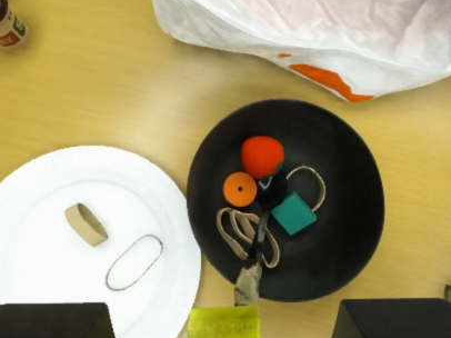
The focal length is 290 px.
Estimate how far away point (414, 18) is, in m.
0.355
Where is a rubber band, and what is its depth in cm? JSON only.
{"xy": [241, 252], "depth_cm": 26.5}
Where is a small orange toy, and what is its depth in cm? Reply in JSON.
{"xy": [250, 188], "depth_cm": 29.6}
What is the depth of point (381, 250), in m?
0.300
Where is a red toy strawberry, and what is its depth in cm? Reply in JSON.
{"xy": [253, 153], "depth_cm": 27.0}
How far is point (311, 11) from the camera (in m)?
0.338
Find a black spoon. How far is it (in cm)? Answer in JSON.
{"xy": [271, 196], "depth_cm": 29.7}
